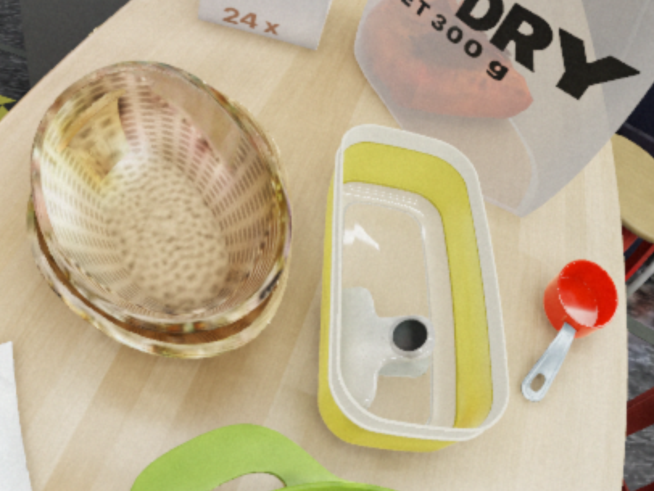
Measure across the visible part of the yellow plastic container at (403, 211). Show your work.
Real size ≈ 11.9 cm
Edges: (322, 285), (499, 291)
Size in the image = √((499 - 322)² + (291 - 285)²) = 177 px
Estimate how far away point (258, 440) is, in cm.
26.1
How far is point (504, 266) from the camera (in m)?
0.454
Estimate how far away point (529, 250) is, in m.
0.469
